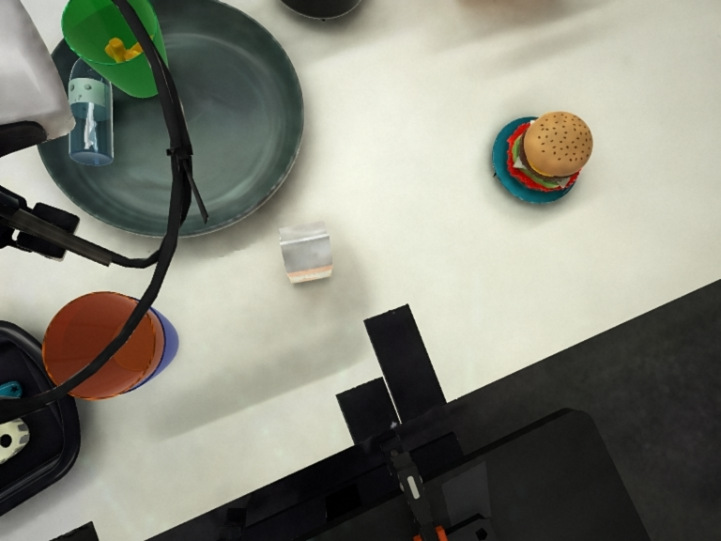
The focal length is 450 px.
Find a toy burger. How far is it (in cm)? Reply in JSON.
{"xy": [540, 167], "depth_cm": 43.9}
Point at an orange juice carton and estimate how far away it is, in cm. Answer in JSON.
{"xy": [304, 251], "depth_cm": 36.1}
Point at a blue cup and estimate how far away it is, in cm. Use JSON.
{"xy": [168, 356], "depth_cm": 37.2}
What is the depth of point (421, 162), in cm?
48.4
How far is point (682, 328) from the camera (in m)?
1.32
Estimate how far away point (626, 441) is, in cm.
124.8
